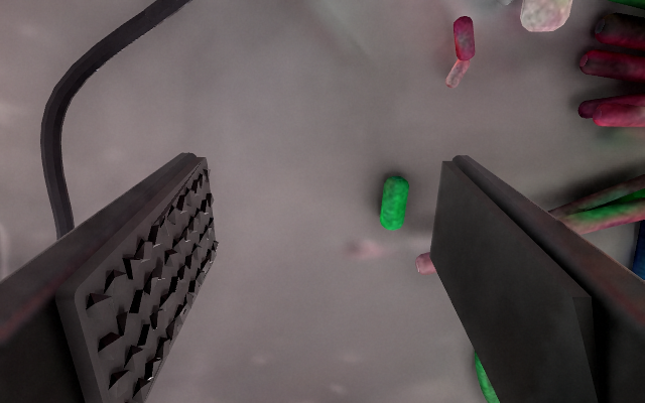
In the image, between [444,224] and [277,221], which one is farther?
[277,221]

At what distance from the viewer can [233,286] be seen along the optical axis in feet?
0.551

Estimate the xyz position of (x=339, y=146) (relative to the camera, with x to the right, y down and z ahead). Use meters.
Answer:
(0.006, -0.020, 0.145)

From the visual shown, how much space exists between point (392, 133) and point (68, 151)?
0.118 meters

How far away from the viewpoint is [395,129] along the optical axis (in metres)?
0.143

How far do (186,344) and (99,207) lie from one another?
74 millimetres

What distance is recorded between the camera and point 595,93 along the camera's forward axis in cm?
14.1

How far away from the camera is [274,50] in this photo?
0.429 ft

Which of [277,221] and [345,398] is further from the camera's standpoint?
[345,398]

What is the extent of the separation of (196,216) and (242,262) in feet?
0.293

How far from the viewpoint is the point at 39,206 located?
0.491 ft

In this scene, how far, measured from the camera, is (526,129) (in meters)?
0.145

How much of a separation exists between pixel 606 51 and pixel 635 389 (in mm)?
133

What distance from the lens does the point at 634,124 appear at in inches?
5.18

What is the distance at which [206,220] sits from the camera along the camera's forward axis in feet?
0.281

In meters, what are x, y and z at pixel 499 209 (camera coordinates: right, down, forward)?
(0.028, 0.001, 0.061)

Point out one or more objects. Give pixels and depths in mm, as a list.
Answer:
- black cord (82,75): 84 mm
- small green pellet (390,204): 146 mm

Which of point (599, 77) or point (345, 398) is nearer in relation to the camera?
point (599, 77)
